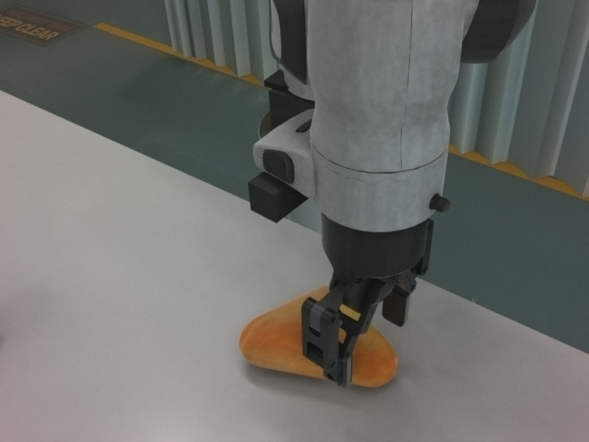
I need the actual distance from the point at x=108, y=289 to the point at x=412, y=295, not the on-screen one.
Answer: Approximately 31.2 cm.
If you measured from the camera, would the point at x=347, y=146 or the point at x=526, y=150 be closer?
Answer: The point at x=347, y=146.
Of the point at x=534, y=247 and the point at x=161, y=270, which sits deeper in the scene?
Answer: The point at x=534, y=247.
Looking at this photo, what's the depth of the point at x=304, y=204?
Answer: Approximately 109.8 cm.
